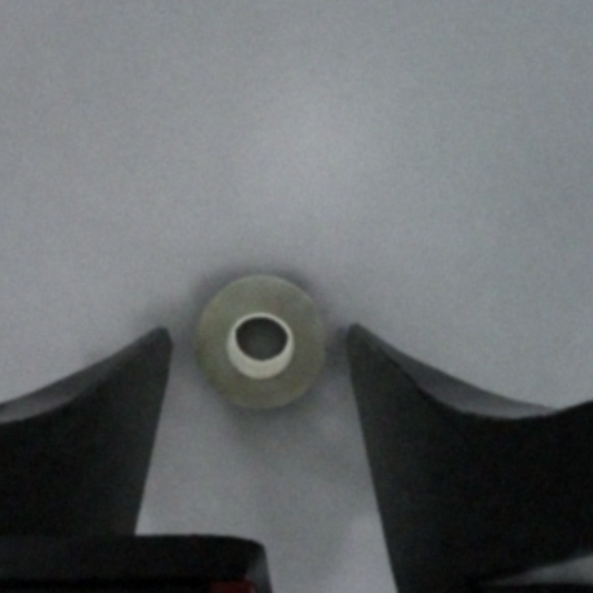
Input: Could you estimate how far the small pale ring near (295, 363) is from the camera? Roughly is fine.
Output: 0.15 meters
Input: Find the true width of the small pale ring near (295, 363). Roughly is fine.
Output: 0.05 meters
